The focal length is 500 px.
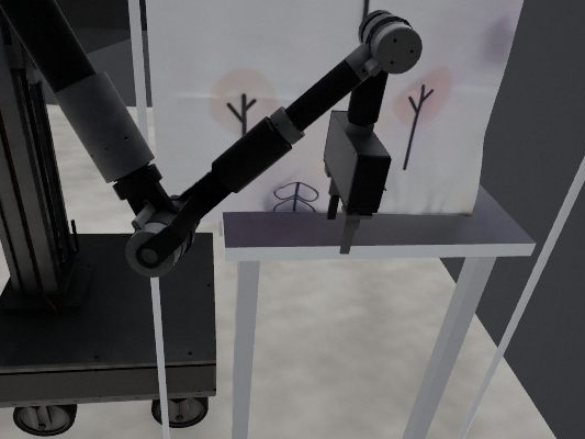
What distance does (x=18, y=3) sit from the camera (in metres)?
0.515

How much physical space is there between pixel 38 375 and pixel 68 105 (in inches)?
30.36

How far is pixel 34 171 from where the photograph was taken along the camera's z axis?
1.012 metres

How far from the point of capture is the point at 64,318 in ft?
3.873

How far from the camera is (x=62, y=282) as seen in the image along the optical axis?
1.188 m

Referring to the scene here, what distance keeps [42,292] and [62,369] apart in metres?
0.210

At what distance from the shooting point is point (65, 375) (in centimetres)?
108.7

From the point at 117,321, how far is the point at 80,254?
30.6 centimetres

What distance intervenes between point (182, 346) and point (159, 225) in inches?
25.28

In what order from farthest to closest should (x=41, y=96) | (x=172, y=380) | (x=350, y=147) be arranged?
(x=172, y=380)
(x=41, y=96)
(x=350, y=147)

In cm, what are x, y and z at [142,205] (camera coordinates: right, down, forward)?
(-18.8, -1.7, 61.5)

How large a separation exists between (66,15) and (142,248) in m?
0.469

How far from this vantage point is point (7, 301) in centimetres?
119.0

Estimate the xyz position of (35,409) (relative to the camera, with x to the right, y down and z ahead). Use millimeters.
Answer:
(-636, 472, 1208)

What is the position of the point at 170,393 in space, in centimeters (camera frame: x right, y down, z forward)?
(-29.0, 41.4, 117.4)

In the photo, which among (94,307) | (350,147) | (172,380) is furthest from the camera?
(94,307)

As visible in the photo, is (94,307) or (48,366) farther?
(94,307)

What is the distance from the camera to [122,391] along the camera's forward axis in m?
1.141

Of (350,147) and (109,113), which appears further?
(350,147)

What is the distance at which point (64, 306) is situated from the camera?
1.193 metres

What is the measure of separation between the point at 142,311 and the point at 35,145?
0.463 metres

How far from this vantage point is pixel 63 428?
1.297 meters

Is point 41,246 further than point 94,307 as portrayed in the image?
No
